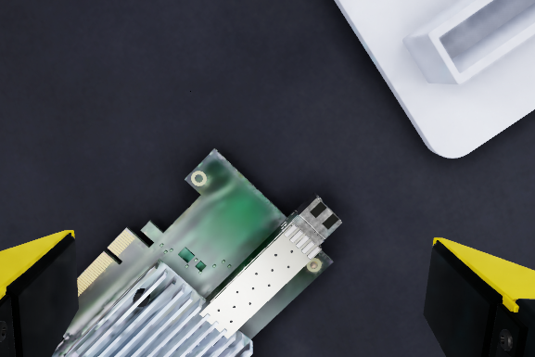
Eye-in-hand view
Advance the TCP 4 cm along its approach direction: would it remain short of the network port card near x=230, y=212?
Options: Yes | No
Yes
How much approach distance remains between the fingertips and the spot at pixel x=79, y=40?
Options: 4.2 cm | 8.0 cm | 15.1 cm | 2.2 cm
8.0 cm
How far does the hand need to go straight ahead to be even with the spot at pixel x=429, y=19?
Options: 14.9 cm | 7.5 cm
7.5 cm
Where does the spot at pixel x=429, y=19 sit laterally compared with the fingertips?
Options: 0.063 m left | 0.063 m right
0.063 m right
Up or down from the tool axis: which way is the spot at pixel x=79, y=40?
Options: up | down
up
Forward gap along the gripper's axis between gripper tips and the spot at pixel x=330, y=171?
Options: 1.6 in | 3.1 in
3.1 in
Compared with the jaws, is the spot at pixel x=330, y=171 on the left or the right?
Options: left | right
right
